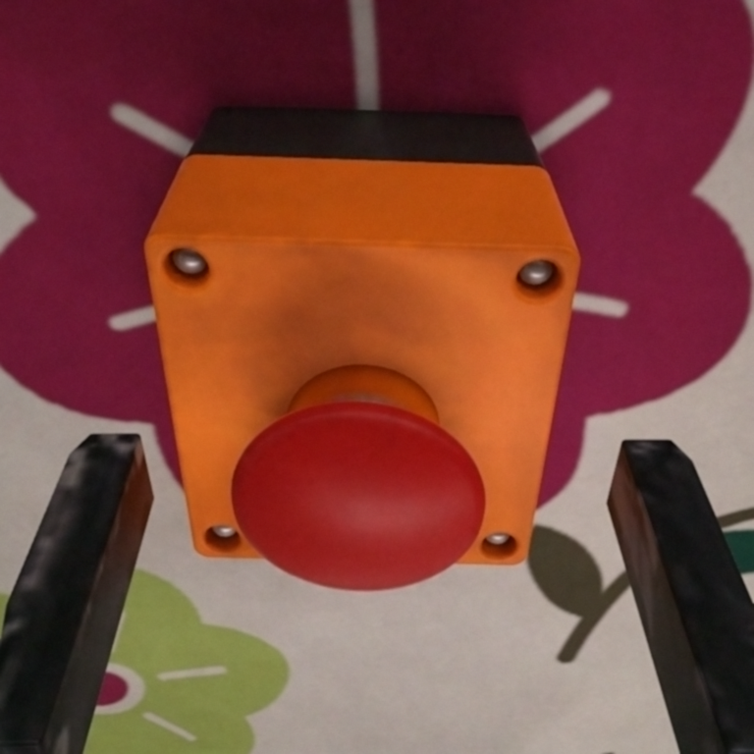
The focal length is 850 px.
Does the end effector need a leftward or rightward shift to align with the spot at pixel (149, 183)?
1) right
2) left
2)

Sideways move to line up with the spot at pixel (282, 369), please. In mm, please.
left 19 mm

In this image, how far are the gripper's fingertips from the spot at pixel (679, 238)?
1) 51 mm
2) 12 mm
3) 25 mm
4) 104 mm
4)

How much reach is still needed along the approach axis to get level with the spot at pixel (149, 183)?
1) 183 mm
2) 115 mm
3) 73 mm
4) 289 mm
3)

